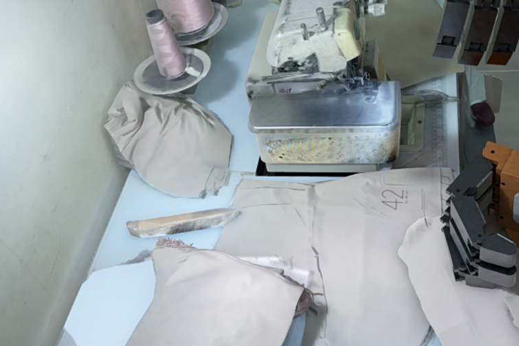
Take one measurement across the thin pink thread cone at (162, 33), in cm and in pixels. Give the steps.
Real span ≈ 11.1 cm
Edges: (155, 9), (175, 76)
Span in the image = √((175 − 155)² + (76 − 9)²) = 70 px
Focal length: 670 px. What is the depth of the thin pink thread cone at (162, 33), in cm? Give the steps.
Distance = focal length × real span ÷ span in the image = 670 × 11.1 ÷ 70 = 106.2 cm
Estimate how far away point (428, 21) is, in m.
1.260
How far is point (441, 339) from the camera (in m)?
0.789
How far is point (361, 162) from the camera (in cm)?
101.6
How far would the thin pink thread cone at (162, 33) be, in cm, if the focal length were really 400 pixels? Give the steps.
Distance = focal length × real span ÷ span in the image = 400 × 11.1 ÷ 70 = 63.4 cm
